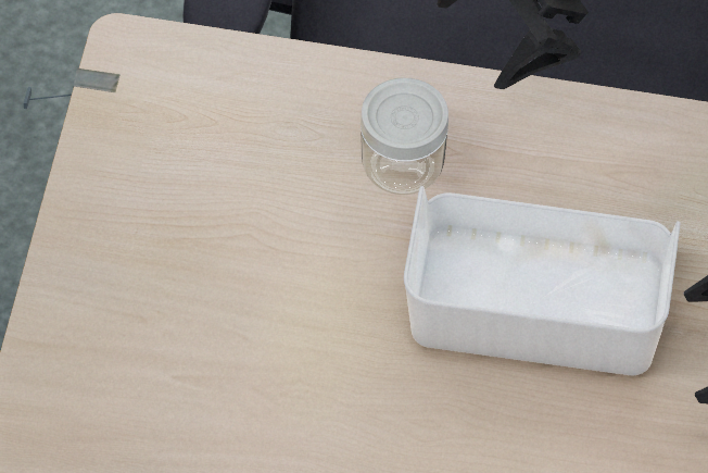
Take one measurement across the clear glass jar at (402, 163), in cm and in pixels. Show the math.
True size ~ 7.4 cm
Endpoints: (362, 163), (444, 164)
Size in the image = sqrt((444 - 362)**2 + (164 - 163)**2) = 82 px
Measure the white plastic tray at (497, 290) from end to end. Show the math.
True size ~ 23.8 cm
Endpoints: (405, 264), (669, 300)
Size in the image = sqrt((669 - 405)**2 + (300 - 264)**2) = 266 px
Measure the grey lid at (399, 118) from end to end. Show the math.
True size ~ 7.9 cm
Endpoints: (360, 118), (448, 118)
Size in the image = 448 - 360 = 88 px
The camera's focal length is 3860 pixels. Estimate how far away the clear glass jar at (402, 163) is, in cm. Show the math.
Distance = focal length * true size / size in the image = 3860 * 7.4 / 82 = 348.3 cm
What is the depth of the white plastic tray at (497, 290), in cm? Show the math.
Distance = focal length * true size / size in the image = 3860 * 23.8 / 266 = 345.4 cm
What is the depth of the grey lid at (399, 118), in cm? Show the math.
Distance = focal length * true size / size in the image = 3860 * 7.9 / 88 = 346.5 cm
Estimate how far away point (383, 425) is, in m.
3.395
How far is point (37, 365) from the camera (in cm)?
341.3
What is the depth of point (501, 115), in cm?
360.8
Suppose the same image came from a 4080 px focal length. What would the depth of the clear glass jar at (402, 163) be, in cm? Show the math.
Distance = focal length * true size / size in the image = 4080 * 7.4 / 82 = 368.2 cm
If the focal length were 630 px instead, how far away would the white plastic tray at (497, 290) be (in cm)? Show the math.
Distance = focal length * true size / size in the image = 630 * 23.8 / 266 = 56.4 cm
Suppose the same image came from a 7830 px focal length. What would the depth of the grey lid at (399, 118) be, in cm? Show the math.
Distance = focal length * true size / size in the image = 7830 * 7.9 / 88 = 702.9 cm
